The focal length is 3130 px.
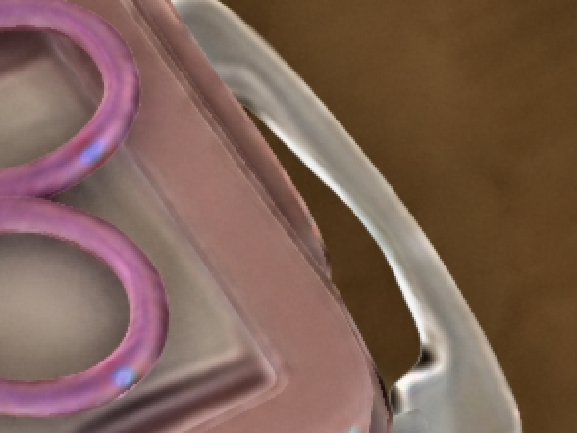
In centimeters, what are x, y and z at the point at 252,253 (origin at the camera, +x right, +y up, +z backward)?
(-0.4, -0.4, -32.2)

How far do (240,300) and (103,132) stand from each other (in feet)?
0.075

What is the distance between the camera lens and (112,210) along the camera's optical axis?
12.78 inches

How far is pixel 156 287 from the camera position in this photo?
314 mm

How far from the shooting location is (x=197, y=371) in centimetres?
31.5

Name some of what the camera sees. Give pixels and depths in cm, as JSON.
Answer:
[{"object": "pink lidded clear box", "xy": [466, 384], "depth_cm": 34.9}]

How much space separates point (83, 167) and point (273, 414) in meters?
0.033

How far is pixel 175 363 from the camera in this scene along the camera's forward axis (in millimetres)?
315

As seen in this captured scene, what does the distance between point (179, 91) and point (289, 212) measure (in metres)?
0.019

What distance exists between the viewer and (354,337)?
0.318 meters

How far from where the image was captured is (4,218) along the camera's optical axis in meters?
0.318

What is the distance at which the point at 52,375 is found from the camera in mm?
313

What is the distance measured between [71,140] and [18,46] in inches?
0.69

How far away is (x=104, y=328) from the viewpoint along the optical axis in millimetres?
317

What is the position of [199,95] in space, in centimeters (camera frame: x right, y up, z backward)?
(-1.0, 1.3, -34.6)
